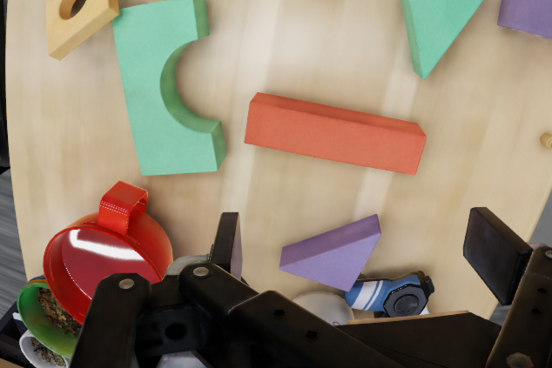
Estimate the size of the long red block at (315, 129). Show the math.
Actual size ≈ 14.9 cm
Opposite edges: (247, 116), (422, 151)
Size in the image = √((422 − 247)² + (151 − 116)²) = 178 px
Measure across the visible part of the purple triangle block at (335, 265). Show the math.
Actual size ≈ 6.3 cm
Opposite edges: (324, 232), (345, 291)
Size in the image = √((345 − 324)² + (291 − 232)²) = 63 px
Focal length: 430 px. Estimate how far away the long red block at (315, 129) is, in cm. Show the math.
Depth = focal length × actual size / size in the image = 430 × 14.9 / 178 = 36.0 cm
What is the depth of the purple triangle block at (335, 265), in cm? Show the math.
Depth = focal length × actual size / size in the image = 430 × 6.3 / 63 = 43.0 cm
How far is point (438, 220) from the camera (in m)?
0.415
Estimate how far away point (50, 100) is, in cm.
39.6
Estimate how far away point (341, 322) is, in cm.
40.9
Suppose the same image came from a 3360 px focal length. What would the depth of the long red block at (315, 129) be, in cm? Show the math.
Depth = focal length × actual size / size in the image = 3360 × 14.9 / 178 = 281.3 cm
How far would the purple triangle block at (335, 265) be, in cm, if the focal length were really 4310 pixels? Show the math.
Depth = focal length × actual size / size in the image = 4310 × 6.3 / 63 = 431.0 cm
